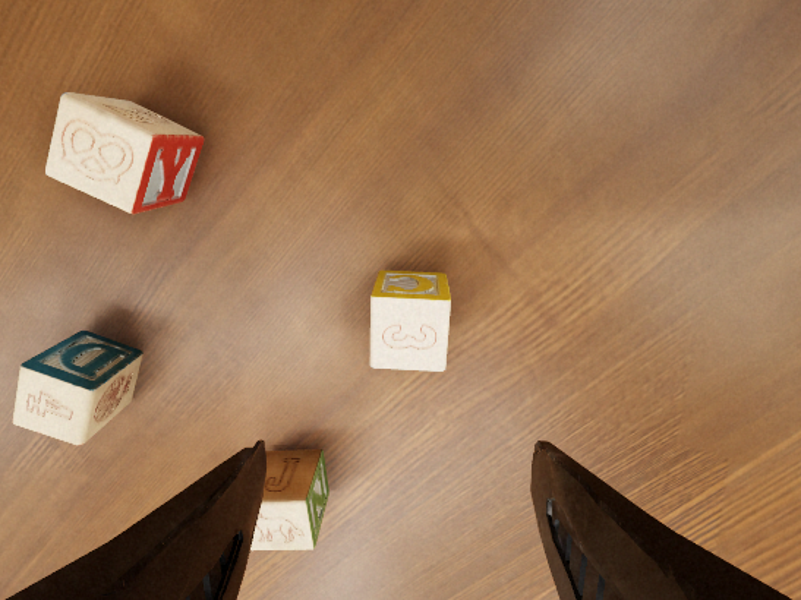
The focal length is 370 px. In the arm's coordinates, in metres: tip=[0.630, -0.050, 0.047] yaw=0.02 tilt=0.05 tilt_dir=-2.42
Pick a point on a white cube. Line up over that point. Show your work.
White cube: at (413, 321)
Going straight down, the gripper lands at: (406, 341)
Offset right in the picture ≈ 0.003 m
Offset up in the picture ≈ 0.009 m
Picture right, in the arm's axes = (cos(yaw), sin(yaw)) = (cos(0.02), sin(0.02)) = (1.000, 0.020)
Picture up, in the arm's axes = (-sin(yaw), cos(yaw)) = (-0.020, 1.000)
Move = offset right × picture right + offset up × picture up = 0.003 × (1.000, 0.020) + 0.009 × (-0.020, 1.000) = (0.003, 0.009) m
Target = tip + move = (0.630, -0.050) + (0.003, 0.009) = (0.633, -0.041) m
Length of the move = √(0.003² + 0.009²) = 0.009 m
Lined up already (within 0.02 m)? 0.009 < 0.02, so yes
